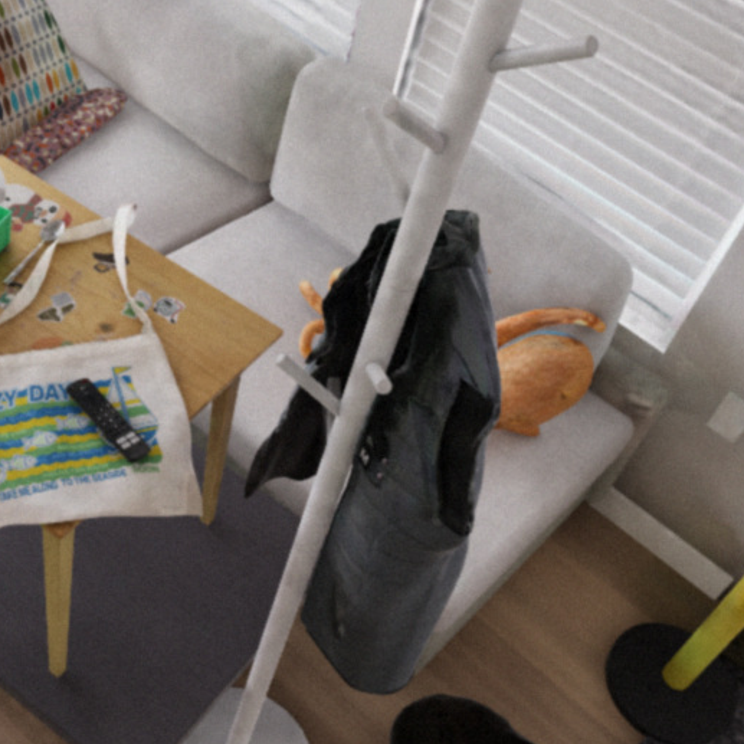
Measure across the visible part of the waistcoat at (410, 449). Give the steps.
Real size ~ 16.0 cm
Endpoints: (360, 433), (483, 473)
Size in the image = sqrt((483 - 360)**2 + (473 - 433)**2) = 129 px
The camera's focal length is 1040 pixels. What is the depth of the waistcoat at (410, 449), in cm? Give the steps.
Distance from the camera = focal length * real size / size in the image = 1040 * 16.0 / 129 = 129.0 cm
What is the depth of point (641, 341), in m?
2.367
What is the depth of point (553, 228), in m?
2.188
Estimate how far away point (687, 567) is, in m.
2.602
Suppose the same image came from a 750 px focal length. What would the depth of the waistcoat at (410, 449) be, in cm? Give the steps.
Distance from the camera = focal length * real size / size in the image = 750 * 16.0 / 129 = 93.0 cm
